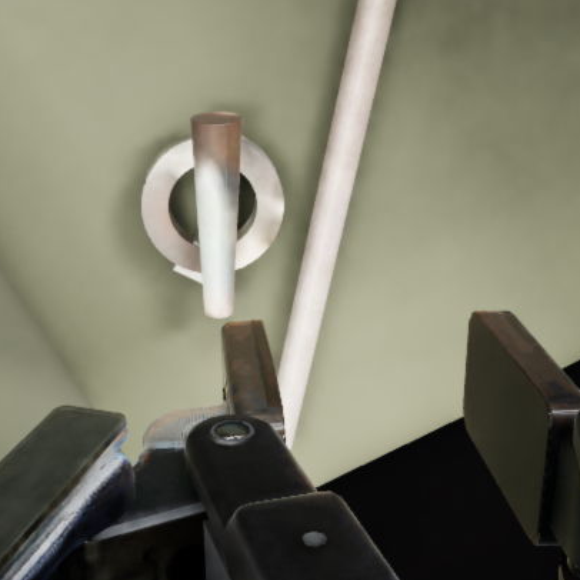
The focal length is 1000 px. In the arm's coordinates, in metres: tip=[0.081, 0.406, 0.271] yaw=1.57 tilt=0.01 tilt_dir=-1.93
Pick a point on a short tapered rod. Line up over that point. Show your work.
Short tapered rod: pixel (213, 137)
Spot straight below the gripper: (250, 86)
Gap right in the image ≈ -0.019 m
Gap up in the image ≈ -0.015 m
Image right, in the arm's axes = (cos(yaw), sin(yaw)) = (cos(1.57), sin(1.57)) = (0.001, 1.000)
Image up, in the arm's axes = (-sin(yaw), cos(yaw)) = (-1.000, 0.001)
Move = gap right × image right + gap up × image up = -0.019 × (0.001, 1.000) + (-0.015) × (-1.000, 0.001) = (0.015, -0.019) m
Goal = tip + move = (0.081, 0.406) + (0.015, -0.019) = (0.096, 0.387) m
Distance to move = √(0.015² + (-0.019)²) = 0.024 m
Lined up before the move (within 0.02 m)? 0.024 ≥ 0.02, so no
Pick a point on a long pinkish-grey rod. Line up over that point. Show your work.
Long pinkish-grey rod: pixel (335, 210)
Spot straight below the gripper: (250, 86)
Gap right in the image ≈ 0.036 m
Gap up in the image ≈ -0.056 m
Image right, in the arm's axes = (cos(yaw), sin(yaw)) = (cos(1.57), sin(1.57)) = (0.001, 1.000)
Image up, in the arm's axes = (-sin(yaw), cos(yaw)) = (-1.000, 0.001)
Move = gap right × image right + gap up × image up = 0.036 × (0.001, 1.000) + (-0.056) × (-1.000, 0.001) = (0.056, 0.036) m
Goal = tip + move = (0.081, 0.406) + (0.056, 0.036) = (0.137, 0.442) m
Distance to move = √(0.056² + 0.036²) = 0.067 m
Lined up before the move (within 0.02 m)? 0.067 ≥ 0.02, so no
